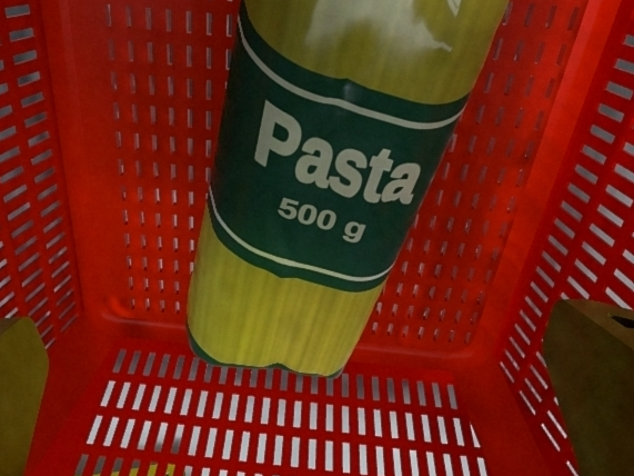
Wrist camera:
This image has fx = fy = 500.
To get my fingers lined up with point (358, 275), which way and how far do I move sideways, in millimetres? Use signs: + is right. 27
To get my fingers lined up with point (532, 78), which way and how far do I move sideways, in millimetres? Use signs: + is right. 88
To get my fingers lined up with the yellow spaghetti package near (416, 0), which way and how far do I move sideways, in millimetres? Positive means right. 36
To get my fingers lined up with point (218, 191), which way and how far do I move sideways, in millimetres? Use signs: + is right. -25
